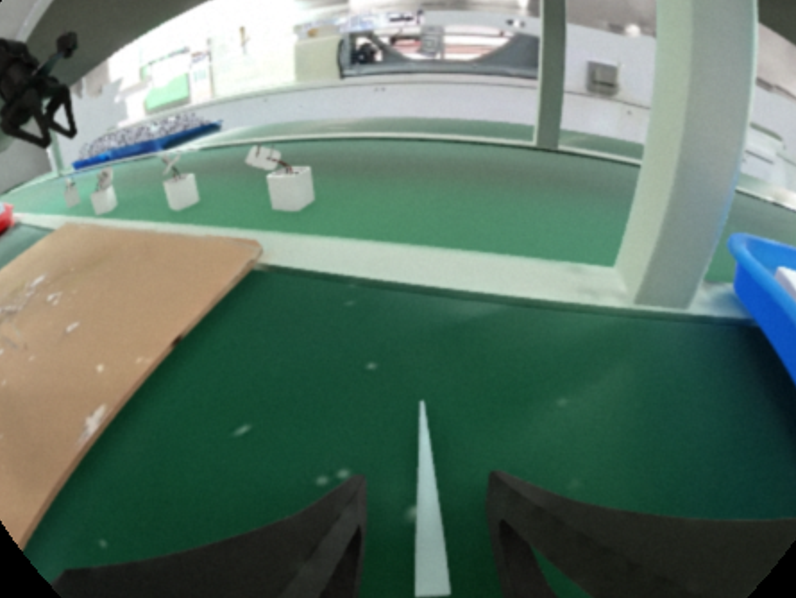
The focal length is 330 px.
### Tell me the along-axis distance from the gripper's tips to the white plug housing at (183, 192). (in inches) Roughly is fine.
9 inches

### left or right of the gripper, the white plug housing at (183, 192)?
left

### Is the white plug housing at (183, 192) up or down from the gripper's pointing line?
up

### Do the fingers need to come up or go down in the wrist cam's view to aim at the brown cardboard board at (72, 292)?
up

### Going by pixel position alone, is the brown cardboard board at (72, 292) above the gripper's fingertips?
yes

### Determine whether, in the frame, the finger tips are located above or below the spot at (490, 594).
above

